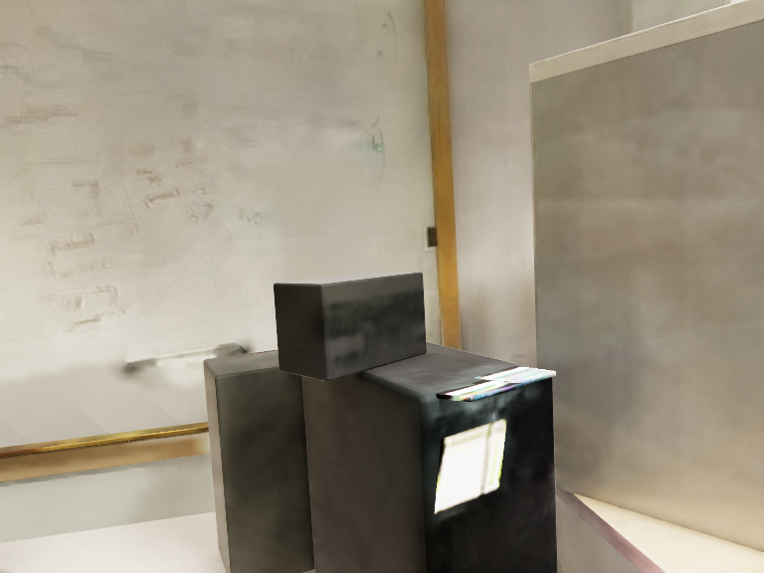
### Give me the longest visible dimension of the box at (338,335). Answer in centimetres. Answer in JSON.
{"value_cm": 21.5}

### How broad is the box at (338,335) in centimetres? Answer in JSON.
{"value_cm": 14.0}

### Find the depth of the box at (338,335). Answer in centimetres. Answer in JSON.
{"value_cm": 69.0}

